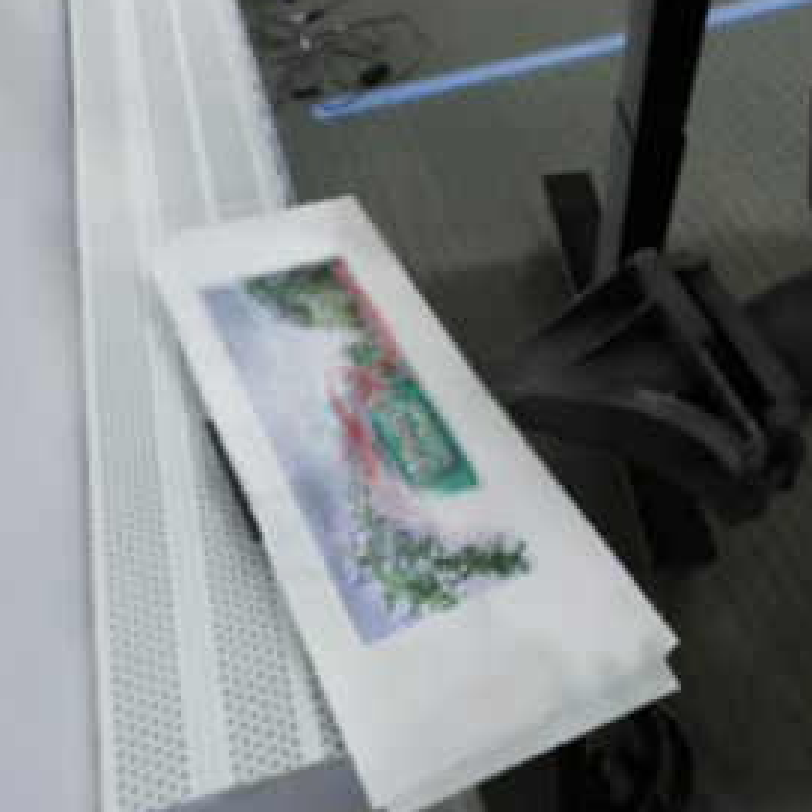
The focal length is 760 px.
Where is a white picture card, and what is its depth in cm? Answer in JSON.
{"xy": [489, 632], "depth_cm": 28.9}
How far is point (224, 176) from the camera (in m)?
0.44
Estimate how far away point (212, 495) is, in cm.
32.6
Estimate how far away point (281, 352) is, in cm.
35.6
